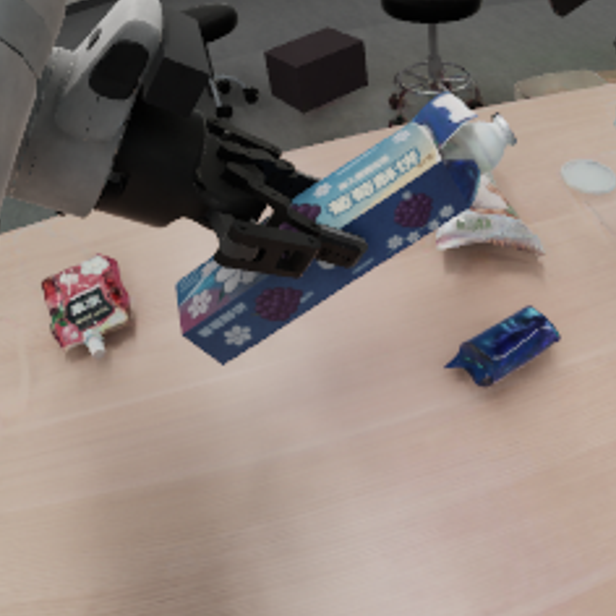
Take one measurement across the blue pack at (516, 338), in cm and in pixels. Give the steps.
Physical size ≈ 8.4 cm
Edge pixels: (467, 370), (547, 320)
Apparent size = √((547 - 467)² + (370 - 320)²) = 94 px
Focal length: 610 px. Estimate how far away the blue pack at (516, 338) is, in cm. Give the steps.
Distance from the camera = focal length · physical size / apparent size = 610 · 8.4 / 94 = 54.5 cm
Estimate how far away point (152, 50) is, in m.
0.273
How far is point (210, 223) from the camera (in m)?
0.338
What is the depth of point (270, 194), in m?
0.357
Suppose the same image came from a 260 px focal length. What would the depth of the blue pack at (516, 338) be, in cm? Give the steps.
Distance from the camera = focal length · physical size / apparent size = 260 · 8.4 / 94 = 23.2 cm
